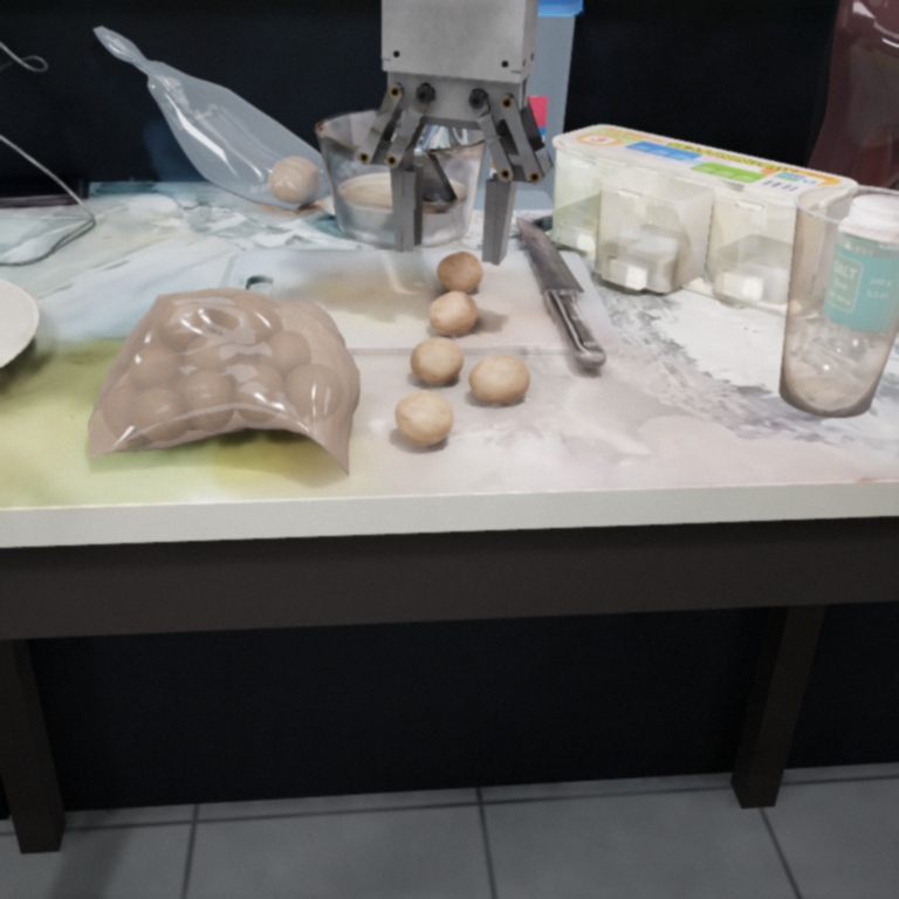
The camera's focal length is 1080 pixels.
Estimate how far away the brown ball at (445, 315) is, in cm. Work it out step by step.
True size: about 3.5 cm
Endpoints: (429, 321), (476, 305)
Size in pixels = sqrt((476 - 429)^2 + (321 - 305)^2) = 50 px
Depth = focal length * true size / size in pixels = 1080 * 3.5 / 50 = 75.6 cm
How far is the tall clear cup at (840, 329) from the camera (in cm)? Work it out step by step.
True size: about 14.8 cm
Endpoints: (833, 417), (852, 185)
Size in pixels = sqrt((852 - 833)^2 + (417 - 185)^2) = 233 px
Depth = focal length * true size / size in pixels = 1080 * 14.8 / 233 = 68.6 cm
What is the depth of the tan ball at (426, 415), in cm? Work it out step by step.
True size: about 3.4 cm
Endpoints: (399, 429), (450, 404)
Size in pixels = sqrt((450 - 399)^2 + (429 - 404)^2) = 57 px
Depth = focal length * true size / size in pixels = 1080 * 3.4 / 57 = 64.4 cm
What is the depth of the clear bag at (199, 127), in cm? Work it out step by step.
True size: about 7.1 cm
Endpoints: (184, 152), (226, 88)
Size in pixels = sqrt((226 - 184)^2 + (152 - 88)^2) = 77 px
Depth = focal length * true size / size in pixels = 1080 * 7.1 / 77 = 99.6 cm
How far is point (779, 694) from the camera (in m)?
1.46
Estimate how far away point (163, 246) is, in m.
0.93
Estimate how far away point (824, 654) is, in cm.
152.2
